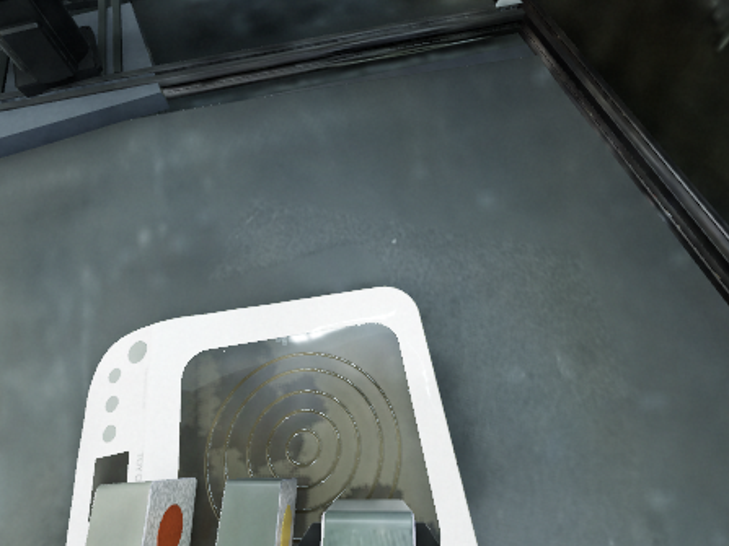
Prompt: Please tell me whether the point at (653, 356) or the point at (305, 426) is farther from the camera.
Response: The point at (653, 356), I'd say.

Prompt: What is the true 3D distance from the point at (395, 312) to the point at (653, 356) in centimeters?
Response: Somewhere around 16.4 cm.

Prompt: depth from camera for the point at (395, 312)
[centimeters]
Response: It's about 21.3 cm away.

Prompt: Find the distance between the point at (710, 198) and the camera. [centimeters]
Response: Around 27.4 cm.

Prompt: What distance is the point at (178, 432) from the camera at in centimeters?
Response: Around 18.6 cm.

